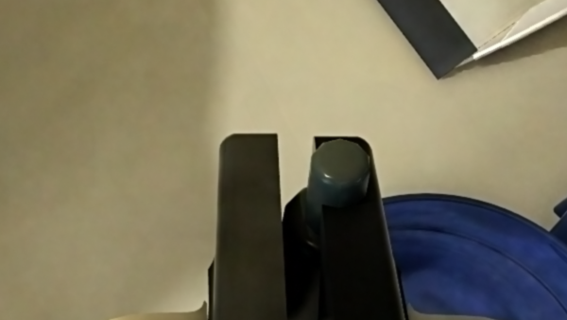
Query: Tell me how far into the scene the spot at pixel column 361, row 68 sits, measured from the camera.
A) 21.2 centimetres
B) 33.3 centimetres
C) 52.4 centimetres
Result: B
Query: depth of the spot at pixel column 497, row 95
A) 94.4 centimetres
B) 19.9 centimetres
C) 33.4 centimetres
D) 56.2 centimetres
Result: C
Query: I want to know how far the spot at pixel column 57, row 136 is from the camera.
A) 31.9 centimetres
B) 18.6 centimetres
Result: A
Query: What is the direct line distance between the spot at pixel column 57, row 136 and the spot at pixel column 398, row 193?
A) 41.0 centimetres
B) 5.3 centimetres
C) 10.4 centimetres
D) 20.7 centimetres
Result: C
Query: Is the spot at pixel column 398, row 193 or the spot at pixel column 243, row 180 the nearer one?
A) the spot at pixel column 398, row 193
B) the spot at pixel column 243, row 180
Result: B
